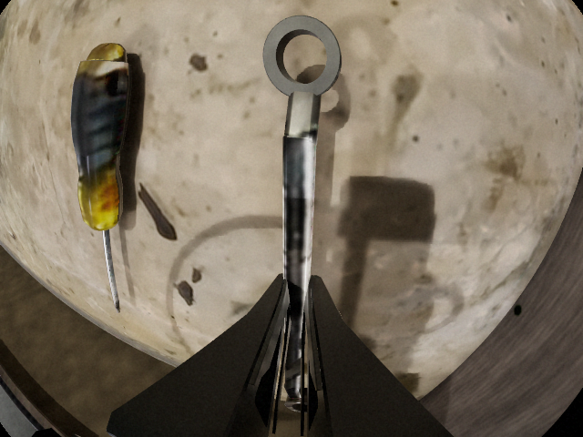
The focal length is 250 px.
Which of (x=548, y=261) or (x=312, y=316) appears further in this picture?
(x=548, y=261)

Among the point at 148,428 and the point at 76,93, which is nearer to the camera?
the point at 148,428

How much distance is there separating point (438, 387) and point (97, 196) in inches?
12.70

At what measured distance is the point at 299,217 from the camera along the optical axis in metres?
0.08

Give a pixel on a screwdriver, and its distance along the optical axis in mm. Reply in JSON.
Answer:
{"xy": [110, 91], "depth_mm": 86}

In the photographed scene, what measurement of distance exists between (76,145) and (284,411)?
0.30 m

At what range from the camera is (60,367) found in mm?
165

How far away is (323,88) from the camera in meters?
0.07

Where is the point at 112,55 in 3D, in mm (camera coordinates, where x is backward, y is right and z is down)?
(-79, -88, -81)

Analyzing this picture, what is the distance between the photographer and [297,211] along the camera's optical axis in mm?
80

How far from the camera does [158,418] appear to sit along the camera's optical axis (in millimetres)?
26

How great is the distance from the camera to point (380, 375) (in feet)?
0.13

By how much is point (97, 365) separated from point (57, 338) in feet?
0.27

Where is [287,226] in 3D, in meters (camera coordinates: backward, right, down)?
(-0.082, -0.001, 0.003)

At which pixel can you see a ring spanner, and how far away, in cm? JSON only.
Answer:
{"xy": [294, 248], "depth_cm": 8.5}

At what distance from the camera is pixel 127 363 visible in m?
0.21

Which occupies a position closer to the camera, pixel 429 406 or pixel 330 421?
pixel 330 421

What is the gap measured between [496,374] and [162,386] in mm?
215

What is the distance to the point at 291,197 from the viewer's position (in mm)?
78
